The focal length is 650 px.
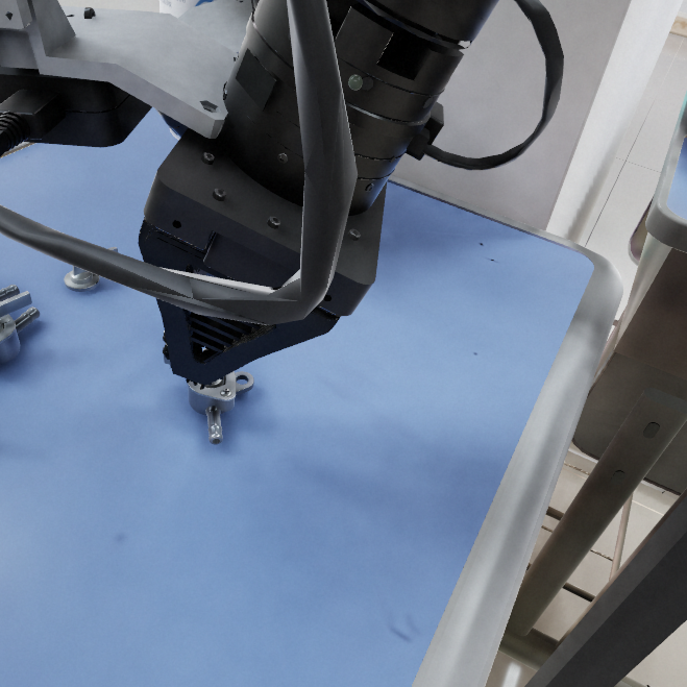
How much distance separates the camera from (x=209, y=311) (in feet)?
0.382

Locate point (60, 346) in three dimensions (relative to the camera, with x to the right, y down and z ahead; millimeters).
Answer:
(-136, 2, 314)

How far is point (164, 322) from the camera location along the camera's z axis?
23.6 centimetres

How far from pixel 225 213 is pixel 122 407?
151mm

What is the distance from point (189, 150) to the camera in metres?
0.184

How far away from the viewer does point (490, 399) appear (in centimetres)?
32.7

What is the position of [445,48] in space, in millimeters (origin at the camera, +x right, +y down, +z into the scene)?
(27, -78, 175)

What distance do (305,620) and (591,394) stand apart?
0.547m

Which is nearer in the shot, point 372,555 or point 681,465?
point 372,555

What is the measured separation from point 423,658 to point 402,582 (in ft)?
0.094

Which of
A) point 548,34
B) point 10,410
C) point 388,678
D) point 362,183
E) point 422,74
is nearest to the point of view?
point 548,34

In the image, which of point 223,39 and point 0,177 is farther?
point 0,177

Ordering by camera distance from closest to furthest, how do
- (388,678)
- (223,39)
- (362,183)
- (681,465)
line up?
(362,183)
(388,678)
(223,39)
(681,465)

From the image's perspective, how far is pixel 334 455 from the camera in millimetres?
287

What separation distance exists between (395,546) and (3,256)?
26.3 centimetres

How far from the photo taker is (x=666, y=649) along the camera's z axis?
105.7 cm

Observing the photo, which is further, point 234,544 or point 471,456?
point 471,456

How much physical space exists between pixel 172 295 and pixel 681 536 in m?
0.444

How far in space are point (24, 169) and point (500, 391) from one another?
0.333m

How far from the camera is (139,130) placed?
489mm

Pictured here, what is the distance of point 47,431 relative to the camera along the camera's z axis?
0.276m

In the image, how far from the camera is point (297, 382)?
12.51 inches

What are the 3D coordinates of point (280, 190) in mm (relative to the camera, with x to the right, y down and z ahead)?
(-18, -44, 189)
